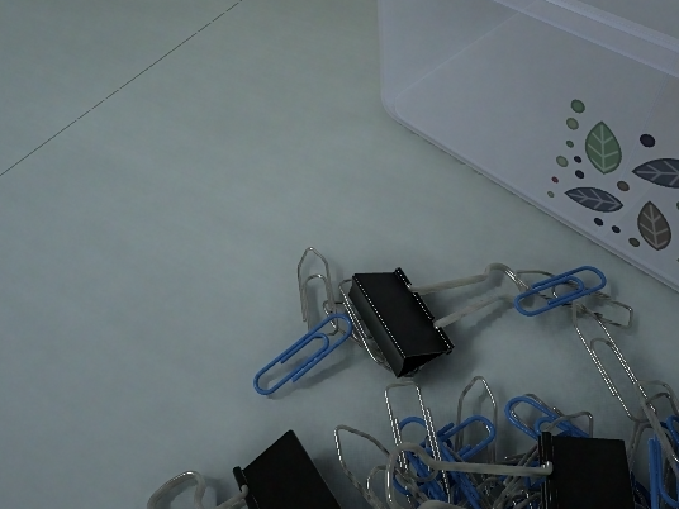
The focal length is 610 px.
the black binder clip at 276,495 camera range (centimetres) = 11.9
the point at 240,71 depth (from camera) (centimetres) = 22.8
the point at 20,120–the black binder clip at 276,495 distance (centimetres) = 16.7
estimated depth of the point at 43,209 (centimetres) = 18.4
